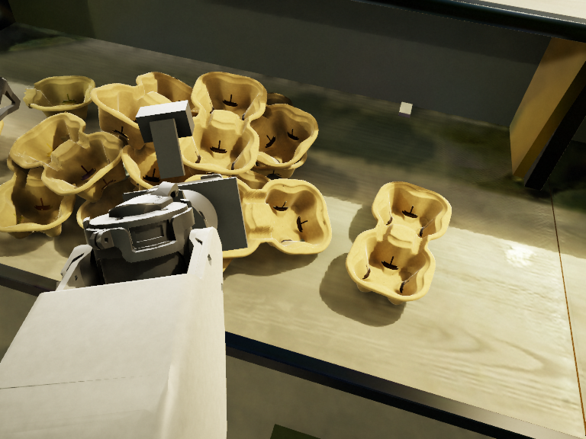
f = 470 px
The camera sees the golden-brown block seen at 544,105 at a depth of 0.744m.
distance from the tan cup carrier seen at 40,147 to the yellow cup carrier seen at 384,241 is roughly 0.536m
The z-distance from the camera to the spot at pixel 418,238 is 0.651m.
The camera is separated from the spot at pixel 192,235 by 0.293m.
